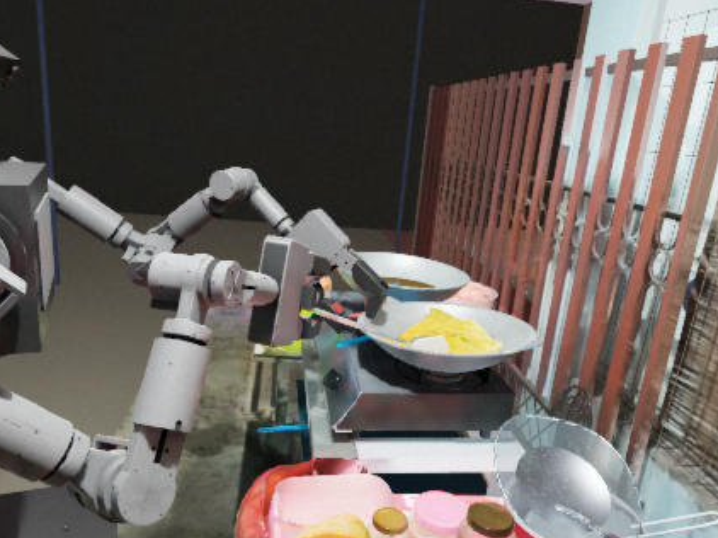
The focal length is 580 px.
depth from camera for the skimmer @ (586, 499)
3.0 ft
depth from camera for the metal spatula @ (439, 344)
4.0 ft
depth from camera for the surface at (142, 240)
4.5 ft
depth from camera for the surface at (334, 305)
4.4 ft
